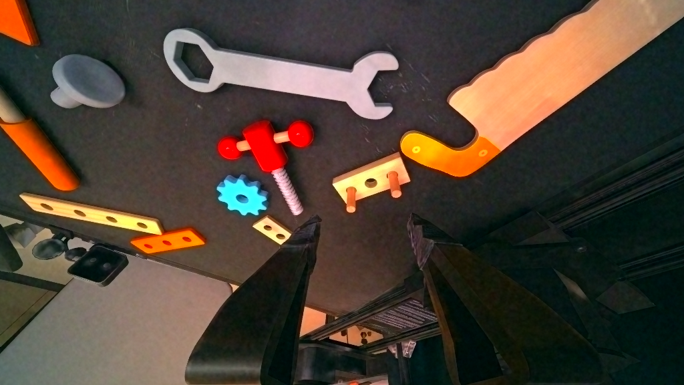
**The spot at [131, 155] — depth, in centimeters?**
About 21.3 centimeters.

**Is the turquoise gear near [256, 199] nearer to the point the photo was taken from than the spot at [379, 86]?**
No.

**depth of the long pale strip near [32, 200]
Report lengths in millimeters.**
About 258 millimeters.

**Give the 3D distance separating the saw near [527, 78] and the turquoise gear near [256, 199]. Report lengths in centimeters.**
About 25.1 centimeters.

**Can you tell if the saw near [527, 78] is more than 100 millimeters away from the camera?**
Yes.

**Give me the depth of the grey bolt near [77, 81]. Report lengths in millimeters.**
About 141 millimeters.

